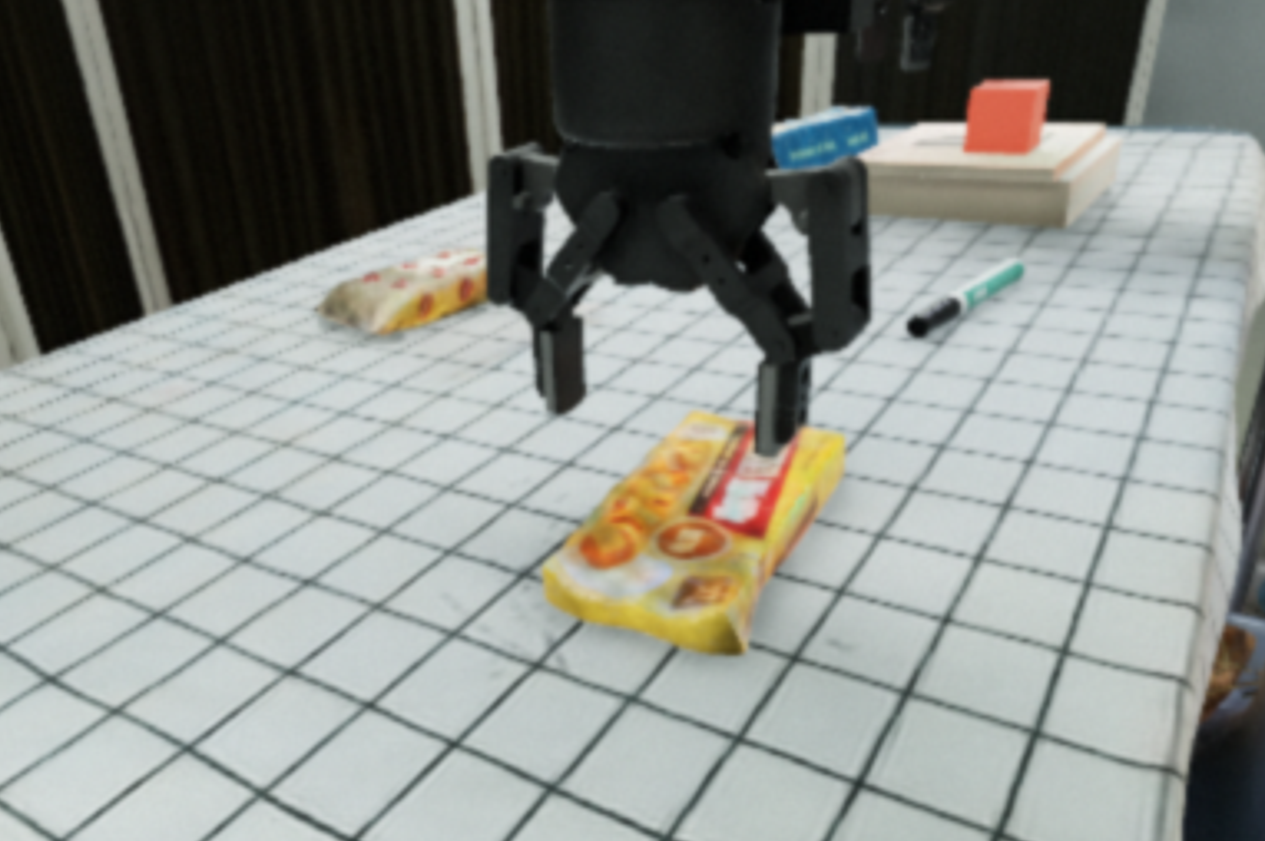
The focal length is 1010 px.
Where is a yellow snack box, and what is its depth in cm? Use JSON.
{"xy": [726, 511], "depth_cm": 40.5}
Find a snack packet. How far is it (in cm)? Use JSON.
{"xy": [432, 276], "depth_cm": 72.1}
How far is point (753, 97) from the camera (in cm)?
31.8
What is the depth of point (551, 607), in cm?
38.9
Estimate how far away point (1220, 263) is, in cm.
69.1
